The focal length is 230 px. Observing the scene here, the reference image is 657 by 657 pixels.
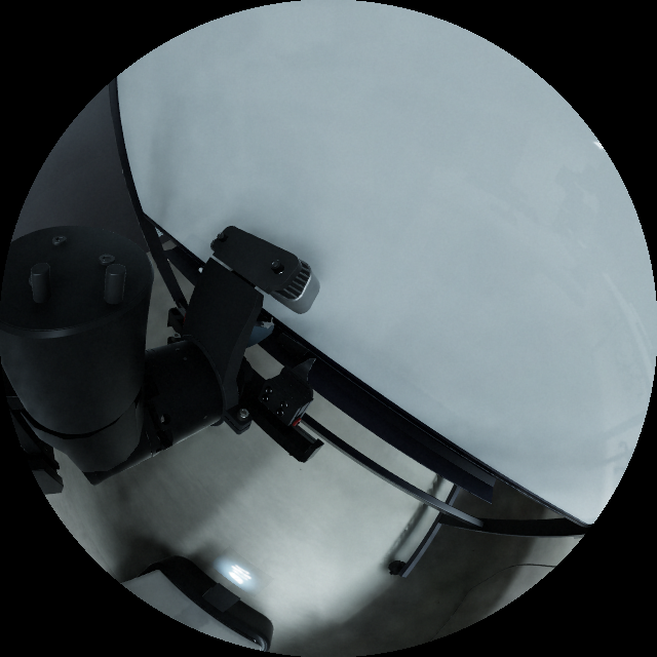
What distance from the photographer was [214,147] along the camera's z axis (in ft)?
0.42

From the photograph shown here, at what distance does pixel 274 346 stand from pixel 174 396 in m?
0.15

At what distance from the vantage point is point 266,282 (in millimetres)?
101

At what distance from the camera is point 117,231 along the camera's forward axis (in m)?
1.00

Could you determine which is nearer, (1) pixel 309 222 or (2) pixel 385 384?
(1) pixel 309 222

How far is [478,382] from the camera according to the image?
0.407ft

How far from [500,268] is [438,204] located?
3.9 centimetres

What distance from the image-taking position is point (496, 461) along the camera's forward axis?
159 mm

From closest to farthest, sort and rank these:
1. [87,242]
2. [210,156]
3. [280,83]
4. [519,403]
1. [87,242]
2. [280,83]
3. [519,403]
4. [210,156]

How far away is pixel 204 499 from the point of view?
22.30 inches

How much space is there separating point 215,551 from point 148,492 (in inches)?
13.46

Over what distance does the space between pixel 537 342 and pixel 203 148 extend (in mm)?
282

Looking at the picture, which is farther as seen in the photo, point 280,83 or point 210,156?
point 210,156

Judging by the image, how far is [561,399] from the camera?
82 mm

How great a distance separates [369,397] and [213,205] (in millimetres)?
255

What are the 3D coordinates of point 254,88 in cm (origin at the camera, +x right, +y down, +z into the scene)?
(-4.5, -14.6, 7.7)

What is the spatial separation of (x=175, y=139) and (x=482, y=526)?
0.98m

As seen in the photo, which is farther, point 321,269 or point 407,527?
point 407,527

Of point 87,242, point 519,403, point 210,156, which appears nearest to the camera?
point 87,242

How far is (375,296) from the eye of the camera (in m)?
0.14

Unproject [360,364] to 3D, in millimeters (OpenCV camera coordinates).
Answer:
(29, 33, 203)

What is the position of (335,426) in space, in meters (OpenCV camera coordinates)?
(0.026, 0.376, 0.816)

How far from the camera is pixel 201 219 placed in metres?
0.22
